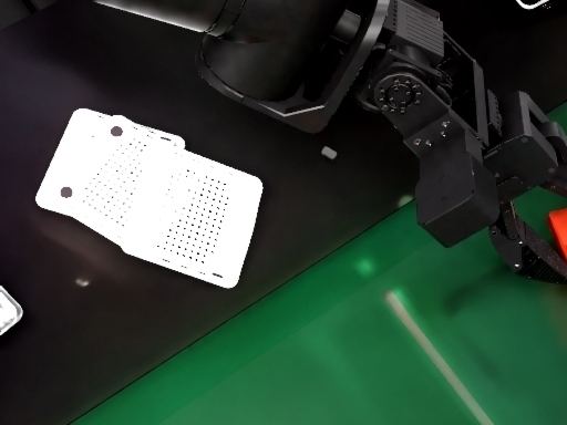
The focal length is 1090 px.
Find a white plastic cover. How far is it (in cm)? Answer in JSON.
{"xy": [171, 157], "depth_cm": 91.2}
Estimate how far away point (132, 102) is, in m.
0.97
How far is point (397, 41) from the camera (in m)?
0.74
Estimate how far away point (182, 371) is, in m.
0.86
